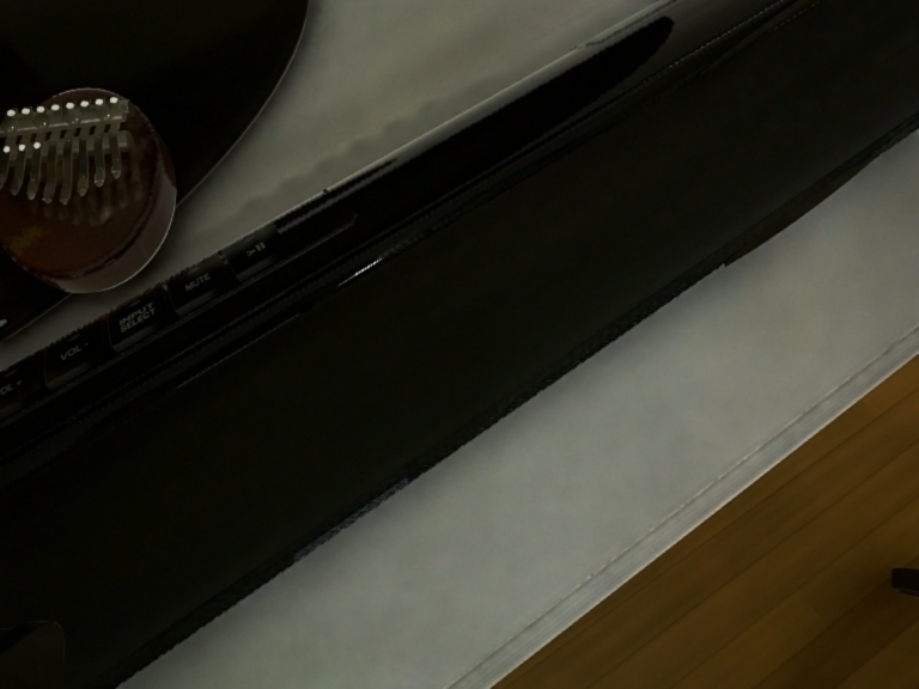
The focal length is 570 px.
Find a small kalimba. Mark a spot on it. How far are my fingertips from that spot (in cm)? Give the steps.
Where the fingertips would meet: pixel (485, 650), depth ≈ 6.9 cm
Small kalimba: pixel (85, 209), depth ≈ 18.7 cm
Ahead = object depth − fingertip depth = 18.7 − 6.9 = 11.8 cm
Right of the fingertips ≈ -12.6 cm
Down from the fingertips ≈ -8.1 cm
Total distance = √(ahead² + right² + down²) = √(11.8² + (-12.6)² + (-8.1)²) = 19.1 cm
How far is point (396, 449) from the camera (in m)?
0.131
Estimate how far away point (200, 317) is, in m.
0.111
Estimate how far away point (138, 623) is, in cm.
11.8
